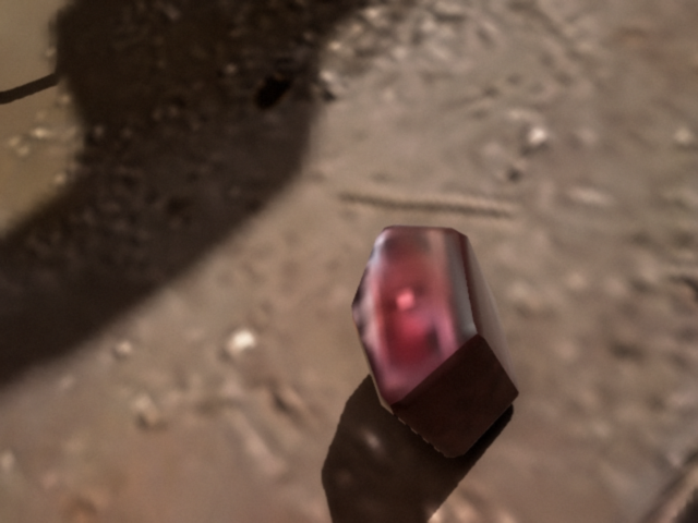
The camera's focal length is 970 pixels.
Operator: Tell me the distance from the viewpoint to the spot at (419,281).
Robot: Roughly 226 mm
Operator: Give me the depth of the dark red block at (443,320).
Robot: Roughly 219 mm
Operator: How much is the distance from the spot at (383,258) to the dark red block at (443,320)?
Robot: Roughly 24 mm
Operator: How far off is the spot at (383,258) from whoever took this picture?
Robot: Roughly 233 mm
